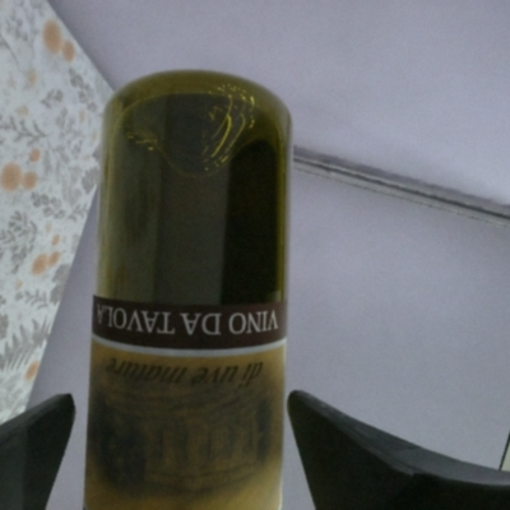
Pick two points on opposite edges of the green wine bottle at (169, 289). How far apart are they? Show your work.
True span ≈ 6.6 cm
Opposite edges: (93, 287), (289, 293)
Apparent span = √((289 − 93)² + (293 − 287)²) = 196 px
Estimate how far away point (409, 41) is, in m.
0.358
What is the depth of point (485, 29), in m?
0.318
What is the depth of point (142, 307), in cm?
10.2
